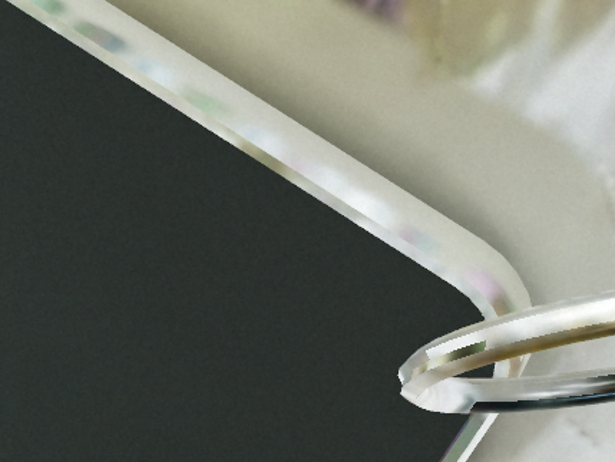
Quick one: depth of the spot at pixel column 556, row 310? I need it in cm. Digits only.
7.1
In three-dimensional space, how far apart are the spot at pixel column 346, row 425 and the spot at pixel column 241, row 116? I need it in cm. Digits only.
3.7
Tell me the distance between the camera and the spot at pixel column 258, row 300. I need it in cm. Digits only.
17.4
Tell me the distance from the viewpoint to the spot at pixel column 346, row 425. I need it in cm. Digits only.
17.6
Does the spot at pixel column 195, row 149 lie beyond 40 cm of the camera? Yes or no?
No.
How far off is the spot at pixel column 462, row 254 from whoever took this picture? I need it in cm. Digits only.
16.6
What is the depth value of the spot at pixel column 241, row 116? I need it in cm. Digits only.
16.8
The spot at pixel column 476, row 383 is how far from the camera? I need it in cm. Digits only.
9.0
